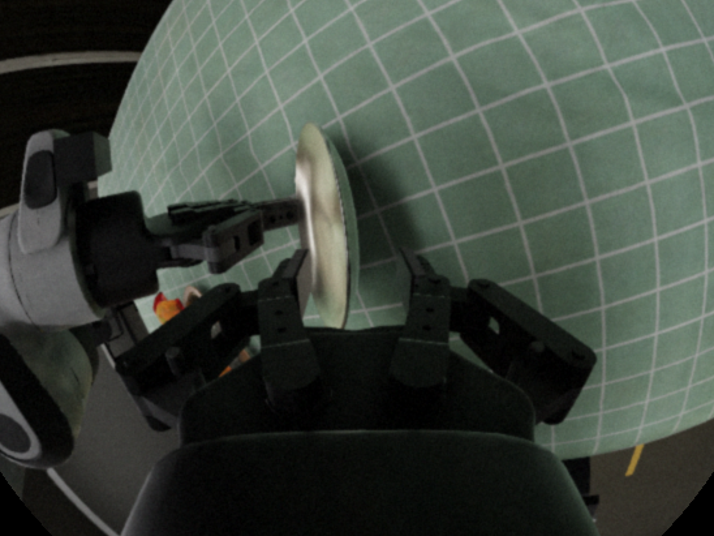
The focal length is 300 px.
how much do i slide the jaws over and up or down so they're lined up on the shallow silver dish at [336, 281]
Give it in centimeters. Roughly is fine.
The end effector points straight at the shallow silver dish after shifting 1 centimetre to the left and 3 centimetres down.
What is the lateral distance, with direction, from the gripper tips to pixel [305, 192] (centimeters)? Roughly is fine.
The sideways correction needed to align the end effector with pixel [305, 192] is 4 centimetres to the left.
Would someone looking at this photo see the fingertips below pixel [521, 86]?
Yes.
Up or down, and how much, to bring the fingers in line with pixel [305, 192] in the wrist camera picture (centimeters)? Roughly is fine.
The gripper's vertical error to pixel [305, 192], expressed in its own frame, is 2 centimetres up.
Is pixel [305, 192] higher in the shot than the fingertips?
Yes.
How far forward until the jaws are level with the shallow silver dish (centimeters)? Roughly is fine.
Along where the gripper points, the separation between its tips and the shallow silver dish is 5 centimetres.
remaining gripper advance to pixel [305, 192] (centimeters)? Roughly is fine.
Along where the gripper points, the separation between its tips and pixel [305, 192] is 11 centimetres.
